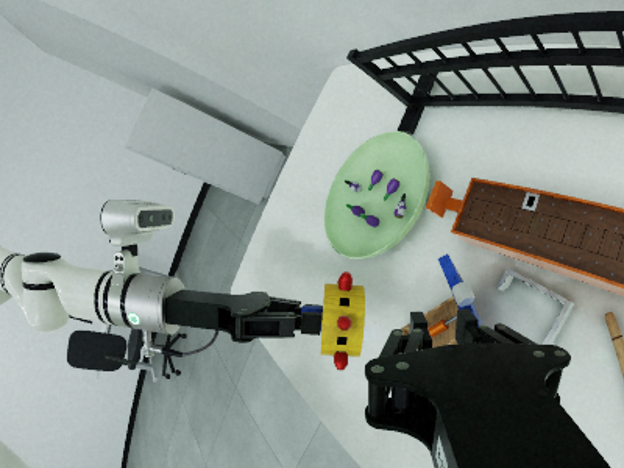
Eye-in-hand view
checking depth order, the railing at (526, 27) or the point at (311, 61) nearer the camera?
the railing at (526, 27)
checking depth order, the point at (429, 467) or the trough at (606, 253) nearer the camera?
the trough at (606, 253)
checking depth order, the yellow cylinder at (331, 339) or the point at (297, 30) nearer the camera?
the yellow cylinder at (331, 339)
checking depth order, the point at (315, 339) or the point at (512, 28) nearer the camera?
the point at (512, 28)
checking depth order, the point at (390, 269) or the point at (421, 418) nearer the camera?
the point at (421, 418)
Give the 3D distance separating the point at (315, 339) and the yellow cylinder at (331, 339). Answer in millimetres. Write numbers in words.
two hundred forty-two millimetres
